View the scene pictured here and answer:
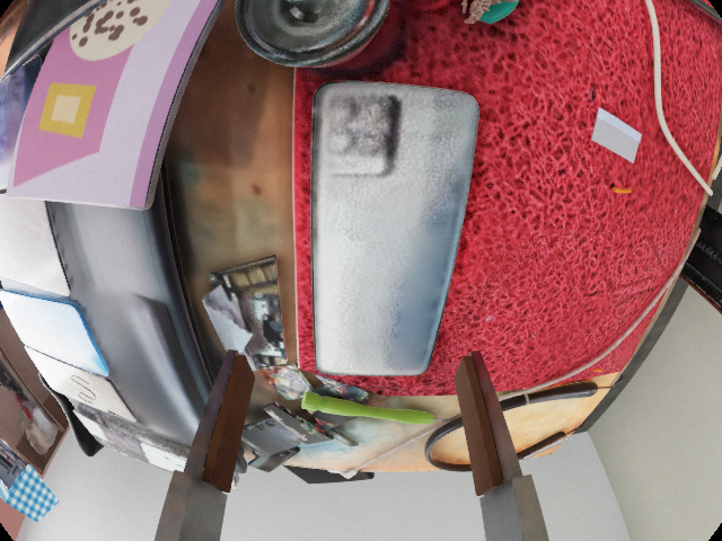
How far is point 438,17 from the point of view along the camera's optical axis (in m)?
0.096

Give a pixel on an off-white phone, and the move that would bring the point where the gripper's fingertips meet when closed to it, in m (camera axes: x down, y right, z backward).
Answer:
(86, 386), offset (0.082, -0.275, -0.099)

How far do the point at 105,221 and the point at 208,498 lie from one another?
0.472ft

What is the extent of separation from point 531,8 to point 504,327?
183 millimetres

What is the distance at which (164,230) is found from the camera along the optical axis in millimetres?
134

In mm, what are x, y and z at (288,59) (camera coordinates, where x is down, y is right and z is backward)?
(-74, -25, -86)

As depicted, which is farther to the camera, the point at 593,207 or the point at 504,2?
the point at 593,207

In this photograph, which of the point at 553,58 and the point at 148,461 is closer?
the point at 553,58

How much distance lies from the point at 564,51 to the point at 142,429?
0.457 m

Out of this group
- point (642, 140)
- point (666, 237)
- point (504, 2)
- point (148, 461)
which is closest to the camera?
point (504, 2)

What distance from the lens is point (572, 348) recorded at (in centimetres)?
19.0

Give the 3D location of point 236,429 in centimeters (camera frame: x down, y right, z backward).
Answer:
(5.2, -4.0, -8.3)

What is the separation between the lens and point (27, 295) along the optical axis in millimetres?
147

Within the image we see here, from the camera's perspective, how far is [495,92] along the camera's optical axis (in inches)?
4.40

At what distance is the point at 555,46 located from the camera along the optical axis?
0.314ft

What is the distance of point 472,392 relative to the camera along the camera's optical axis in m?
0.086

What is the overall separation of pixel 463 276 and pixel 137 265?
0.180 meters

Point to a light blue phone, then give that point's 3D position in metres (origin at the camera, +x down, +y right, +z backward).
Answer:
(42, 331), at (0.058, -0.299, -0.167)

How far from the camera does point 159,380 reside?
18.4 cm
